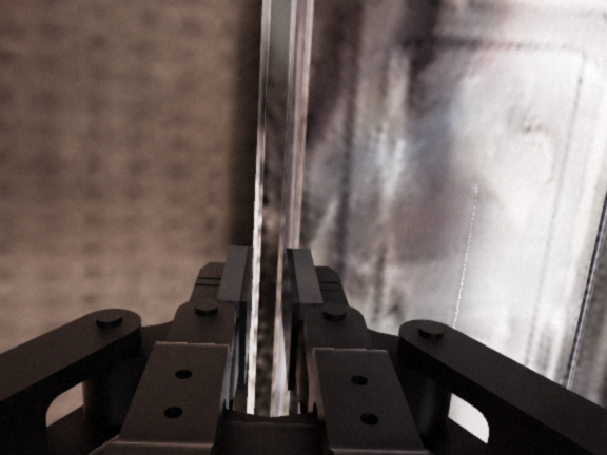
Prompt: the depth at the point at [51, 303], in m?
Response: Roughly 0.156 meters from the viewpoint.

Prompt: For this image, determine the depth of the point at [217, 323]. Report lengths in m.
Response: It's about 0.108 meters away.

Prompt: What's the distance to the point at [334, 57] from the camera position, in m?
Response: It's about 0.164 meters away.

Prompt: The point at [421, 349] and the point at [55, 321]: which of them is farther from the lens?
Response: The point at [55, 321], I'd say.

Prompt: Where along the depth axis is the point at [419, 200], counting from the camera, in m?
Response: Close to 0.192 meters.

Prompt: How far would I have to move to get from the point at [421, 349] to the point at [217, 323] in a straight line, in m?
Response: About 0.038 meters, straight-line.

